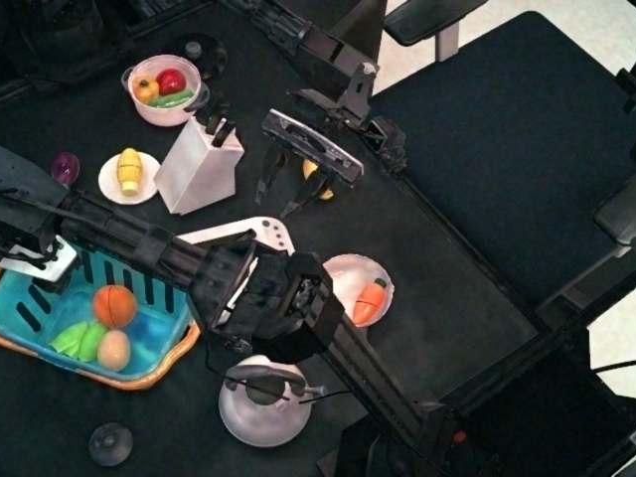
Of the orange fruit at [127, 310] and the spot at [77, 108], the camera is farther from the spot at [77, 108].
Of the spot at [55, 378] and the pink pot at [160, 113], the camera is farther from the pink pot at [160, 113].
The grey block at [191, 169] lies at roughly 45.6 inches from the camera.
